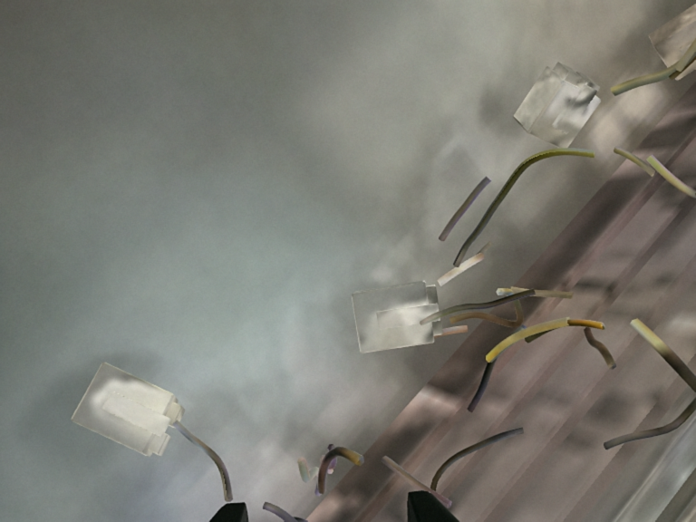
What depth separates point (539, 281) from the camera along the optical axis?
0.368 m

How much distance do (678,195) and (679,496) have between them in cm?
14.1

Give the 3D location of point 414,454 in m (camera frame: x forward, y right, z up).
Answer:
(0.330, 0.027, -0.078)

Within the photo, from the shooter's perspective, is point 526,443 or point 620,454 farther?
point 526,443

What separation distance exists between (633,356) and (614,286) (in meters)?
0.051

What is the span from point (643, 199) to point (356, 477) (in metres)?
0.180

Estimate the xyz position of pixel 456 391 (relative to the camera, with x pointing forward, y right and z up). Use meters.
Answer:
(0.344, 0.046, -0.055)

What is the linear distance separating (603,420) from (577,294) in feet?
0.266

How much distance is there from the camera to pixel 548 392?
29.9 cm

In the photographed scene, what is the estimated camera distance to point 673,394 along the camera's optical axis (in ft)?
0.868

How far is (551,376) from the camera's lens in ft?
1.002

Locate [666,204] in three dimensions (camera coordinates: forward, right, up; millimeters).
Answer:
(344, 135, 24)

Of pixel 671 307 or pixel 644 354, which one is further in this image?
pixel 671 307

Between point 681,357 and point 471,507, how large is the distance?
86 millimetres

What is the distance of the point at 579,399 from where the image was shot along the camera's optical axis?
28.5 cm

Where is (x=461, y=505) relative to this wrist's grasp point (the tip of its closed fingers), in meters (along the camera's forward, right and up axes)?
(0.172, 0.042, -0.048)

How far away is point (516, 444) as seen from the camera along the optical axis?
0.289m

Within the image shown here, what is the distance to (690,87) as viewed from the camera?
416 mm

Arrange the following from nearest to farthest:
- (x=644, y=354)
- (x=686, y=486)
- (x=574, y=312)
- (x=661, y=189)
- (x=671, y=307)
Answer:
(x=686, y=486) → (x=644, y=354) → (x=671, y=307) → (x=574, y=312) → (x=661, y=189)

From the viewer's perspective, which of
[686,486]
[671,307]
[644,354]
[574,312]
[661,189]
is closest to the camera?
[686,486]

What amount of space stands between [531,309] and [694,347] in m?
0.095

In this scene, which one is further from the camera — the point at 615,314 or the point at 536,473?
the point at 615,314

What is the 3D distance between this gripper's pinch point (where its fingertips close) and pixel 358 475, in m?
0.241

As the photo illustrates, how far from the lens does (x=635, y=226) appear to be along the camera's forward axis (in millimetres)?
348

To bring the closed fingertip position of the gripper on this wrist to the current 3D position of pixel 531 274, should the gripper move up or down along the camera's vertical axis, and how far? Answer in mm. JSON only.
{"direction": "up", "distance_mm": 31}

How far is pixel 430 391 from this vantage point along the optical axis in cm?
35.9
